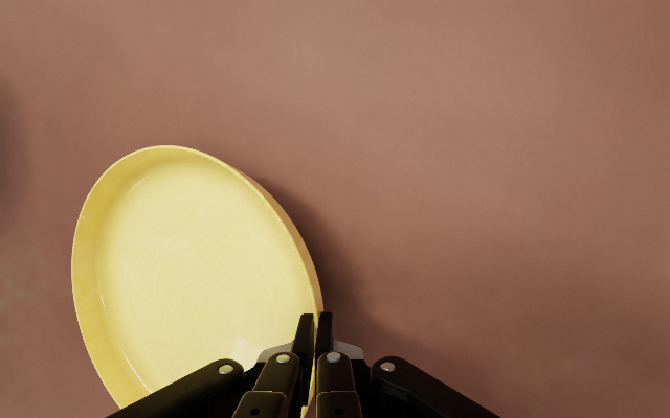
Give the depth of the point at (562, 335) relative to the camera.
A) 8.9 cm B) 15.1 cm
B
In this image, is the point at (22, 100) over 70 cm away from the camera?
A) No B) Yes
A
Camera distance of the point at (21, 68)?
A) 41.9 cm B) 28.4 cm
B
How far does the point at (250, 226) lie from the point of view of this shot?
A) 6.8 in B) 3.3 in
A
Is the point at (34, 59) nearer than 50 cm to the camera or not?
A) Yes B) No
A
